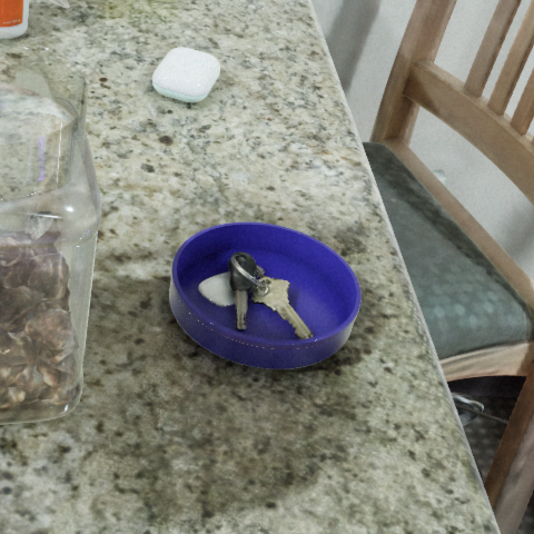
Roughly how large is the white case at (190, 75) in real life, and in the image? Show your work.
True size ≈ 4.6 cm
Edge pixels: (157, 66), (214, 82)
Size in the image = √((214 − 157)² + (82 − 66)²) = 59 px
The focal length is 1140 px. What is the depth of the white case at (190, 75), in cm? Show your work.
Distance = focal length × true size / size in the image = 1140 × 4.6 / 59 = 88.9 cm
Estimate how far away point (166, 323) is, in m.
0.670
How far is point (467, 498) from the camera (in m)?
0.600
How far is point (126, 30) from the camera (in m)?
0.954
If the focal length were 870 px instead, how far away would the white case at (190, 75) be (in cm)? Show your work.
Distance = focal length × true size / size in the image = 870 × 4.6 / 59 = 67.8 cm
